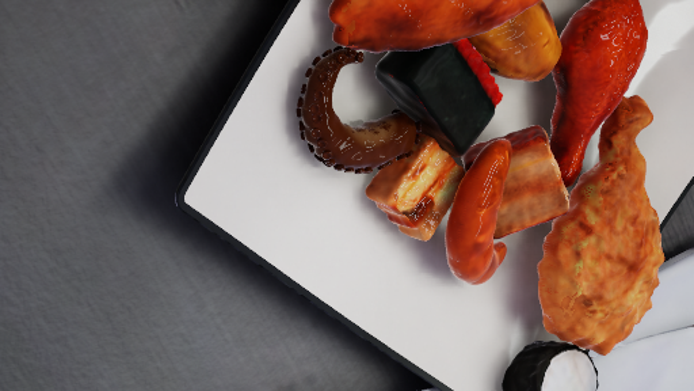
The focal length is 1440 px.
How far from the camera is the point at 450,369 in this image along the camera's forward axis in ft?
1.844

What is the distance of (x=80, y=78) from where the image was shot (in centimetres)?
45.6

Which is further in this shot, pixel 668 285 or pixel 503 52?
pixel 668 285

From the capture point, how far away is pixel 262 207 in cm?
48.5

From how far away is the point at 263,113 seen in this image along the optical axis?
1.560ft

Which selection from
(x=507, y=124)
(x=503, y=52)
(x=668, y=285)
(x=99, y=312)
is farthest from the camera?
(x=668, y=285)

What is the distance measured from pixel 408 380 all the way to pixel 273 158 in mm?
135

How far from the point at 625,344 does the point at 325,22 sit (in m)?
0.223

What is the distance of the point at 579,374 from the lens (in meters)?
0.571

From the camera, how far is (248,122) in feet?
1.546

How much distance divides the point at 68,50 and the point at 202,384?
0.446 feet

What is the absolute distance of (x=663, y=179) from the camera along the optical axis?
605 millimetres

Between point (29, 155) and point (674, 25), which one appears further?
point (674, 25)

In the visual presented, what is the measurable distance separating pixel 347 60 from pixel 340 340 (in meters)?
0.121

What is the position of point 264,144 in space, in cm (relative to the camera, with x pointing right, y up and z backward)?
(-2.7, 1.7, -48.0)

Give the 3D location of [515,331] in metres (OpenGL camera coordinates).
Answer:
(0.068, -0.055, -0.580)

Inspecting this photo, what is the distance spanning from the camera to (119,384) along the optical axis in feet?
1.632
